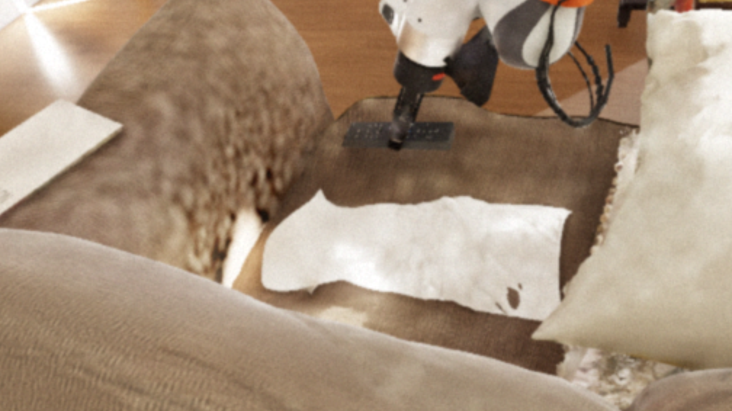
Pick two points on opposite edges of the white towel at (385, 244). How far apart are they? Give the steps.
True size ≈ 40.2 cm
Edges: (273, 231), (559, 264)
Size in the image = √((559 − 273)² + (264 − 231)²) = 288 px
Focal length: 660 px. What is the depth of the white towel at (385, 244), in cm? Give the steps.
Depth = focal length × true size ÷ size in the image = 660 × 40.2 ÷ 288 = 92.1 cm
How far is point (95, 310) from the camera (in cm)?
42.6
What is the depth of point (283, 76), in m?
1.04
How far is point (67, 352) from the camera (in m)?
0.39
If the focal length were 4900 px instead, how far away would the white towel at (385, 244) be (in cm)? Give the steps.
Depth = focal length × true size ÷ size in the image = 4900 × 40.2 ÷ 288 = 684.0 cm
